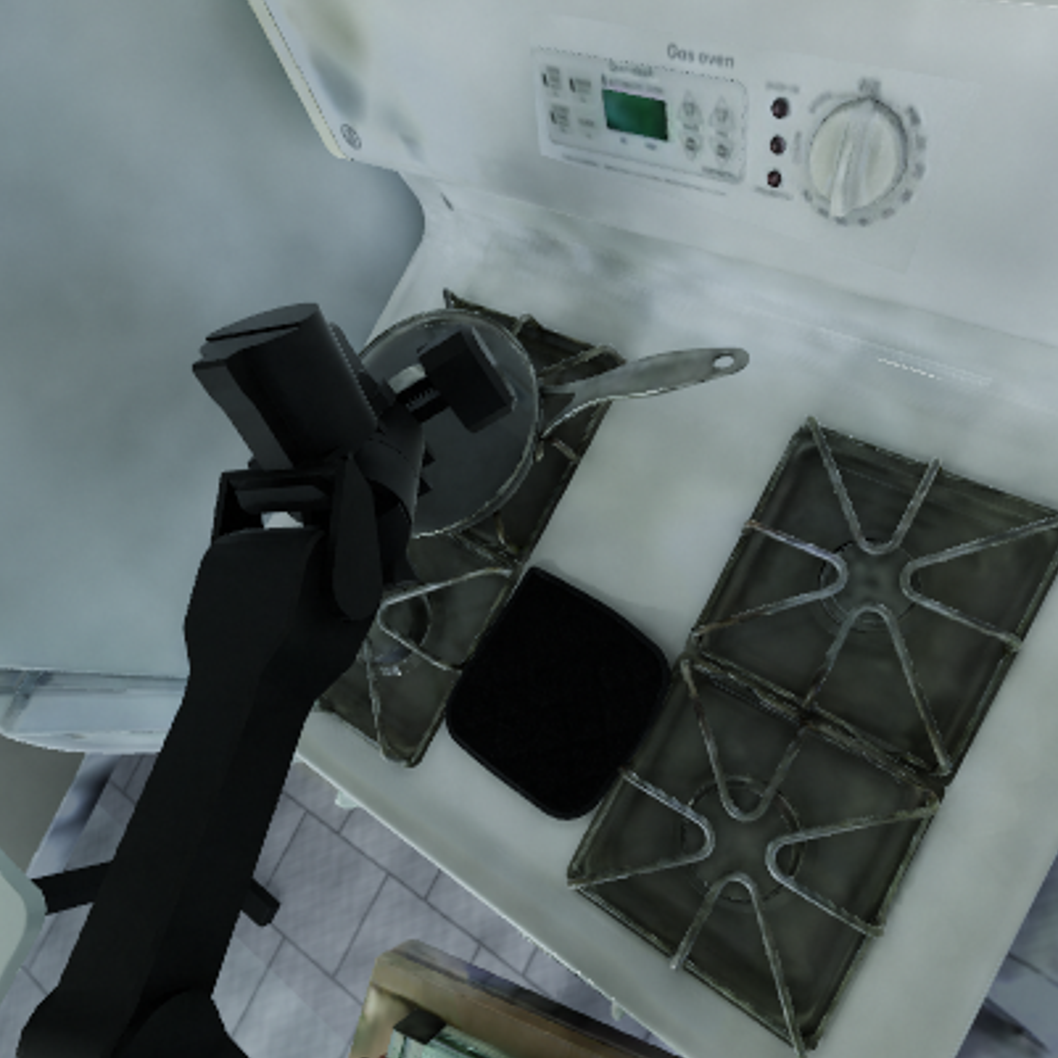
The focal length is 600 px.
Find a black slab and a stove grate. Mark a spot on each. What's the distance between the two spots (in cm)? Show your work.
Black slab: at (563, 750), depth ≈ 51.5 cm
Stove grate: at (835, 560), depth ≈ 45.1 cm
Difference in the image plane ≈ 26.5 cm
Depth difference = 51.5 - 45.1 = 6.4 cm
Total distance = √(difference in the image plane² + depth difference²) = √(26.5² + 6.4²) = 27.3 cm
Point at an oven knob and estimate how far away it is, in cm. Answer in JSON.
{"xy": [848, 154], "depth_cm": 29.5}
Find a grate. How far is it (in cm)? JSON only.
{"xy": [689, 937], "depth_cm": 43.4}
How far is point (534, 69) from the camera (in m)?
0.370
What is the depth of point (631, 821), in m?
0.515
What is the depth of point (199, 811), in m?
0.231
